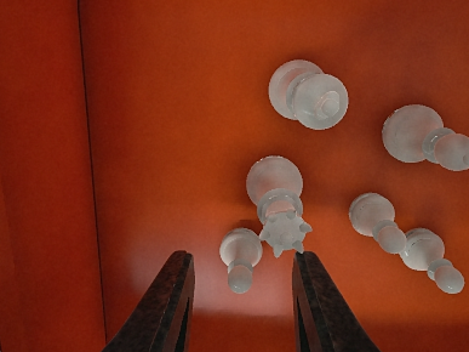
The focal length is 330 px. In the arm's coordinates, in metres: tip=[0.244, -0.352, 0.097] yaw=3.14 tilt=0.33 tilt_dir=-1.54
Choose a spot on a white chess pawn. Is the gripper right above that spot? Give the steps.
White chess pawn: at (421, 248)
Spot straight below the gripper: (244, 235)
Offset right in the image ≈ 0.064 m
Offset up in the image ≈ -0.002 m
Image right, in the arm's axes = (cos(yaw), sin(yaw)) = (cos(3.14), sin(3.14)) = (-1.000, 0.002)
Image up, in the arm's axes = (-sin(yaw), cos(yaw)) = (-0.002, -1.000)
Move = offset right × image right + offset up × image up = 0.064 × (-1.000, 0.002) + (-0.002) × (-0.002, -1.000) = (-0.064, 0.002) m
New position = tip + move = (0.244, -0.352) + (-0.064, 0.002) = (0.180, -0.350) m
Distance to move = √((-0.064)² + 0.002²) = 0.064 m
Lined up (within 0.02 m)? 0.064 ≥ 0.02, so no
